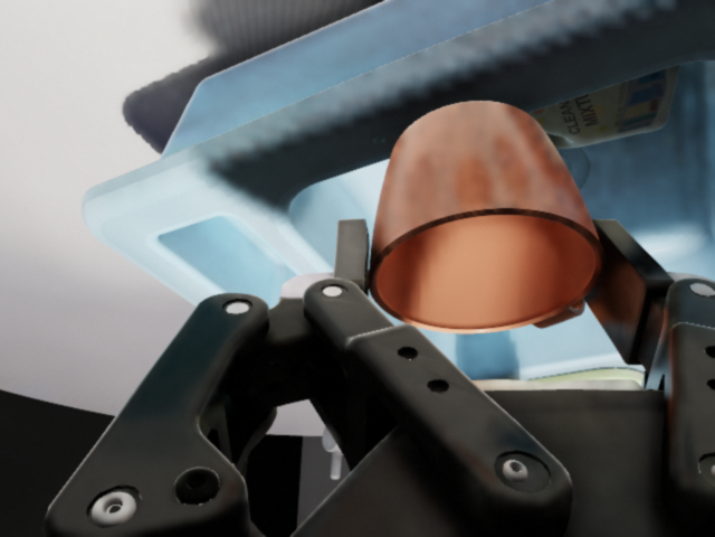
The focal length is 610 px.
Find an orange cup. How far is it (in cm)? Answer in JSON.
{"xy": [480, 265], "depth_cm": 18.7}
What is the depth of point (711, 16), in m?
0.16
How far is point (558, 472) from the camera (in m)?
0.07
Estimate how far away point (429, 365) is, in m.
0.09
